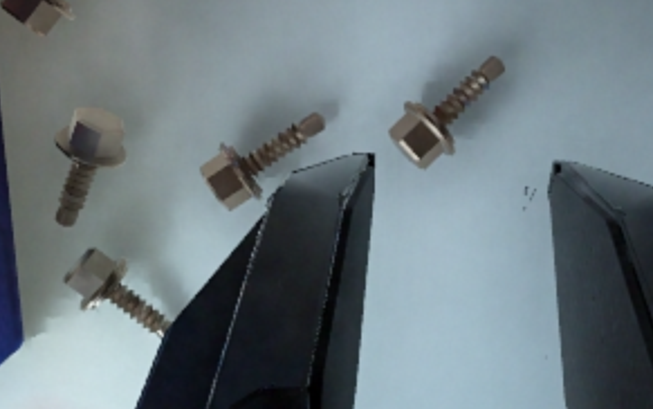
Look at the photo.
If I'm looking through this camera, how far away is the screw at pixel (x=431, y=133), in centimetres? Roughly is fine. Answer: ~12cm
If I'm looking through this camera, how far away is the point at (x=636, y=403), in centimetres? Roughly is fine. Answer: ~6cm
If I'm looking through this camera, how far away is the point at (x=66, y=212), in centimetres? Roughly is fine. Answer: ~13cm
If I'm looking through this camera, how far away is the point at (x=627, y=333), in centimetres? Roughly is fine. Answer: ~6cm
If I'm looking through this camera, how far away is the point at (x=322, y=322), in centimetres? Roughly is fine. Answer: ~6cm
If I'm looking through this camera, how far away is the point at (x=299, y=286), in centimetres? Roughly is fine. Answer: ~7cm
